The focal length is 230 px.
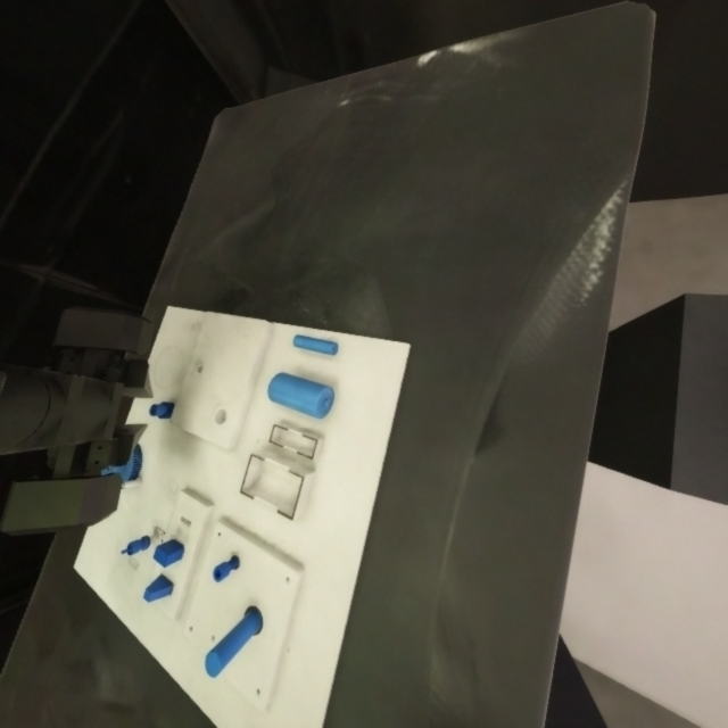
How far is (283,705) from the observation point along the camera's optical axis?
0.656 ft

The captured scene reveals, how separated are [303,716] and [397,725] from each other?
8.0 cm

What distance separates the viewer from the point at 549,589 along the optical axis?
0.538 ft

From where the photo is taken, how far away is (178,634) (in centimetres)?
24.8

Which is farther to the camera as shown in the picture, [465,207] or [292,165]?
[292,165]

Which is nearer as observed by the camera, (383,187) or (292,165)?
(383,187)

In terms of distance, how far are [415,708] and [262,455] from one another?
225 mm

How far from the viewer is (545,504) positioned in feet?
0.569

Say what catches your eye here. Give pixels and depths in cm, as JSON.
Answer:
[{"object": "large blue cylinder", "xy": [289, 394], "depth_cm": 22.1}, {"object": "blue peg", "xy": [239, 638], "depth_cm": 19.2}, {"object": "thin blue rod", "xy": [331, 349], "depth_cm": 23.7}]

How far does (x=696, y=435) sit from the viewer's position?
0.156 metres

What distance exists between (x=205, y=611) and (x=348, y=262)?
393 mm

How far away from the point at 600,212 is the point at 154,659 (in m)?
0.629

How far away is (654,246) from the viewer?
2.567 ft

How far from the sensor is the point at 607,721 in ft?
2.032

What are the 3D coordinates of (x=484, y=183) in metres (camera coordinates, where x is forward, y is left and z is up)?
(0.238, -0.122, 0.183)

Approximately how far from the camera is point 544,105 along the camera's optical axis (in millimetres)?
232

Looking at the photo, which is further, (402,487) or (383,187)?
(383,187)

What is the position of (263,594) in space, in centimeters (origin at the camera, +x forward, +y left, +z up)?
(21.6, 9.3, -21.2)
